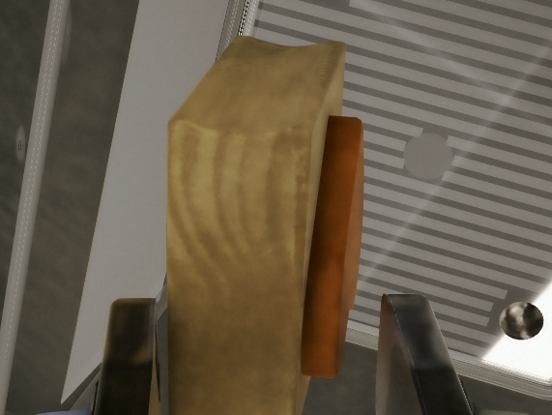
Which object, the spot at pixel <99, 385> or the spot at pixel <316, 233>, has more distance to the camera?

the spot at pixel <316, 233>

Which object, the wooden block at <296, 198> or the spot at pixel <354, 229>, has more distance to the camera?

the spot at pixel <354, 229>

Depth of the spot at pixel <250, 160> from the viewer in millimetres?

around 148 mm

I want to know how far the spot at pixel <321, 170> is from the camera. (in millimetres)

around 166 mm

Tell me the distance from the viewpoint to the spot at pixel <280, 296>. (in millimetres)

around 155 mm

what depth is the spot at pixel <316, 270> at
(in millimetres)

around 161 mm

